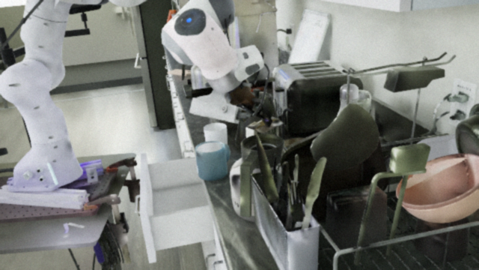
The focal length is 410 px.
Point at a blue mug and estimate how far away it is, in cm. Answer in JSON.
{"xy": [215, 152], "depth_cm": 110.1}
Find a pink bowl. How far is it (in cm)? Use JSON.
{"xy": [443, 187], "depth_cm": 74.3}
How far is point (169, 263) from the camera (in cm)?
215.0
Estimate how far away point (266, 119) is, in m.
1.002
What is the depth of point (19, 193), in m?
1.281
